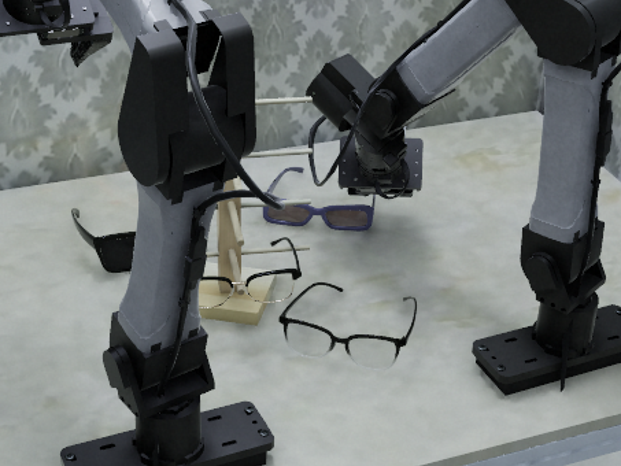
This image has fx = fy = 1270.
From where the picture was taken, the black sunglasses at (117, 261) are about 1.53 metres away.
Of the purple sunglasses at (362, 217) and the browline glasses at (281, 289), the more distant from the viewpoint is the purple sunglasses.
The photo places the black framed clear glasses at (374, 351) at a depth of 1.38 metres.
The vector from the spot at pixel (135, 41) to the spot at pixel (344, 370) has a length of 0.54 metres.
